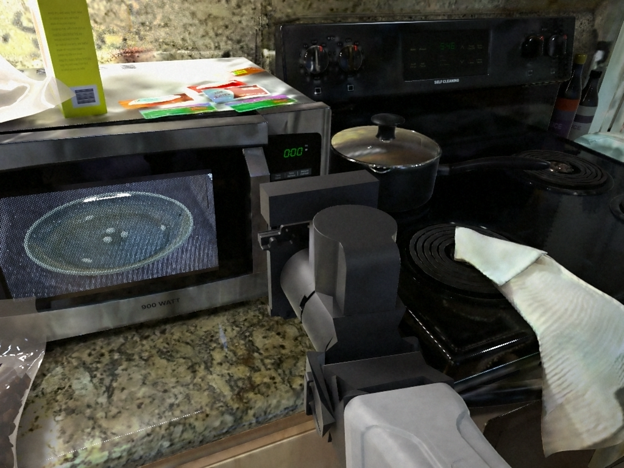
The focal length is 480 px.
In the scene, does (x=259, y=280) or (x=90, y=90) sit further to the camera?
(x=259, y=280)

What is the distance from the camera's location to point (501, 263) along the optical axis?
26.66 inches

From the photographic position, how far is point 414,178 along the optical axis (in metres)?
0.81

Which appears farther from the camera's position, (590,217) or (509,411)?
(590,217)

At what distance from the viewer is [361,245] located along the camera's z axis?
29.7 cm

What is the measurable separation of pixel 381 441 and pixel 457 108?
3.321 feet

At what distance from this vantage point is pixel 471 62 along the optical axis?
1053 millimetres

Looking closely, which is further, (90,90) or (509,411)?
(509,411)

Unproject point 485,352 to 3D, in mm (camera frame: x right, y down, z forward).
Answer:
(209, 143, 580)

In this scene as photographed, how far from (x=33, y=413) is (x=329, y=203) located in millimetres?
444

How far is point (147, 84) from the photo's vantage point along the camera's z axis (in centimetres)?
69.4

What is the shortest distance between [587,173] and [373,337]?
91.1 centimetres

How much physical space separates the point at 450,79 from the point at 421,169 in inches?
13.53

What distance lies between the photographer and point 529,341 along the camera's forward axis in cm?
60.5

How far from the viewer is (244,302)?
2.403 feet

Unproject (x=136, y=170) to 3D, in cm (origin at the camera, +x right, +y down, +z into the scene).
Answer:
(-19.8, -7.1, 54.2)

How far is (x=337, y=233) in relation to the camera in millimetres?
312
